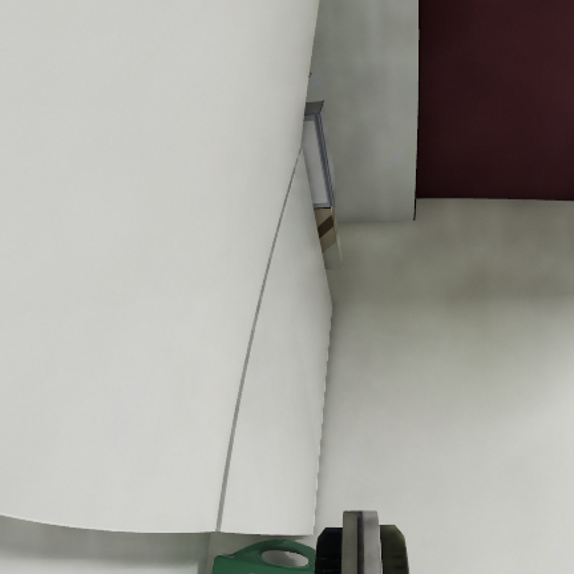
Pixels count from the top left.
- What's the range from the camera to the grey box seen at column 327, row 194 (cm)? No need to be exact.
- That's 89 centimeters.
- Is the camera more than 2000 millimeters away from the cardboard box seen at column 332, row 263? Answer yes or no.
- no
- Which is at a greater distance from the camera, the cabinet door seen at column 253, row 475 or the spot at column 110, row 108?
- The cabinet door seen at column 253, row 475, I'd say.
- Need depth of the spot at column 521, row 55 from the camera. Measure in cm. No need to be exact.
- About 90 centimeters from the camera.
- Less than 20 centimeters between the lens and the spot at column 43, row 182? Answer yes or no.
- yes
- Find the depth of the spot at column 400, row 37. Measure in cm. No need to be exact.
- 87 centimeters or so.
